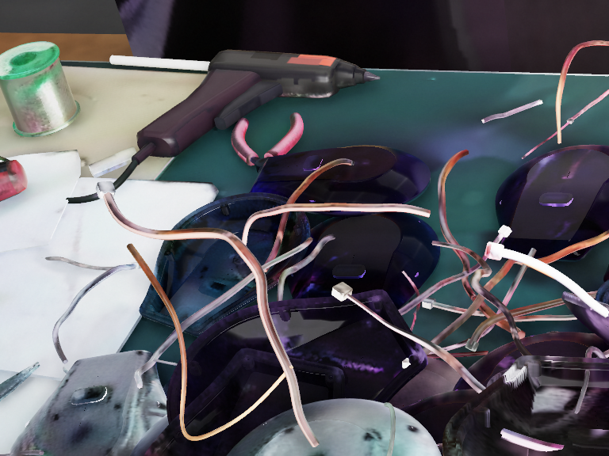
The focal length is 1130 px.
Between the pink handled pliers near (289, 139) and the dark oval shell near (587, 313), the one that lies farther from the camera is the pink handled pliers.
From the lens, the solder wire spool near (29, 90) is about 884 mm away.
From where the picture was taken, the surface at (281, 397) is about 503 mm away.
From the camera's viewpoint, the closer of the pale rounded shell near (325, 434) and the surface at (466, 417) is the surface at (466, 417).
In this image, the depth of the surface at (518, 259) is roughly 423 mm.
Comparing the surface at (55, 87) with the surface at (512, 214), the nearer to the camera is the surface at (512, 214).
